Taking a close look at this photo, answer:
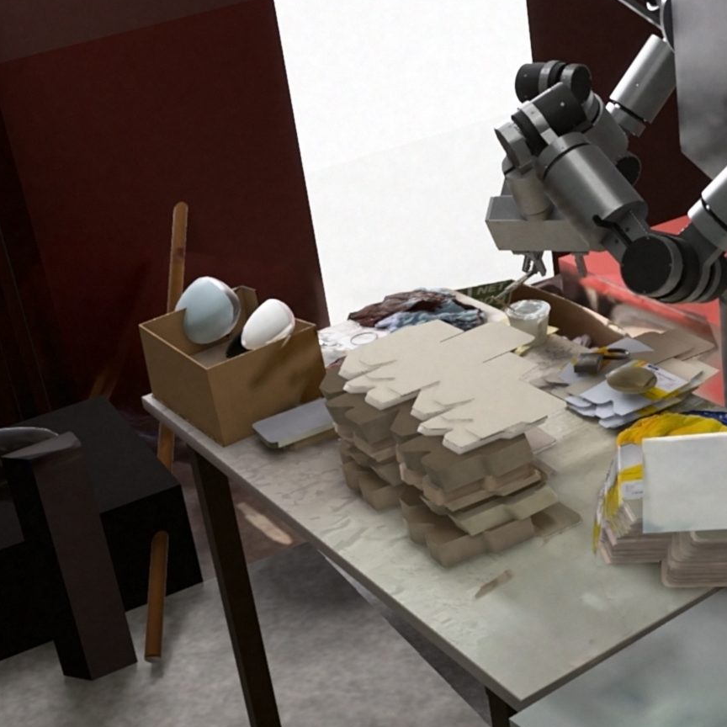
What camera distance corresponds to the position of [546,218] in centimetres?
200.0

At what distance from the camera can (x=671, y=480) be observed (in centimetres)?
178.0

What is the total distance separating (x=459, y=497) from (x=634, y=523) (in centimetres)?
21.9

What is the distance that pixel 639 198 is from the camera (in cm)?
180.0

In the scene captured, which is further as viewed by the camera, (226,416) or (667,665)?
(226,416)

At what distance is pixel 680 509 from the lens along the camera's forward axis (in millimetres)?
1723

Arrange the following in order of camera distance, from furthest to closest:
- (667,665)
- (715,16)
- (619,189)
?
(715,16)
(619,189)
(667,665)

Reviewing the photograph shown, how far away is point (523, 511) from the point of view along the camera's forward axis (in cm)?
187.5

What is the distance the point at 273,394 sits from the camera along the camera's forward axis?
2283 millimetres

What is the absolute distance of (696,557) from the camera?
1.723m

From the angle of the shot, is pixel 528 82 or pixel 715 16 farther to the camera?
pixel 528 82

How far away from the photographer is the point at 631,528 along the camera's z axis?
5.850 ft

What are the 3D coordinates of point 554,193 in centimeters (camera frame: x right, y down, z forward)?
(23.7, -21.1, 183.6)

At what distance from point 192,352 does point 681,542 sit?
39.82 inches

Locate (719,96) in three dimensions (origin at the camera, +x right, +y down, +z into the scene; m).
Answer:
(0.494, -0.372, 2.064)

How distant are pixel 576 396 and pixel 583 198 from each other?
48.1cm

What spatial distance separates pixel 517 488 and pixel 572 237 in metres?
0.373
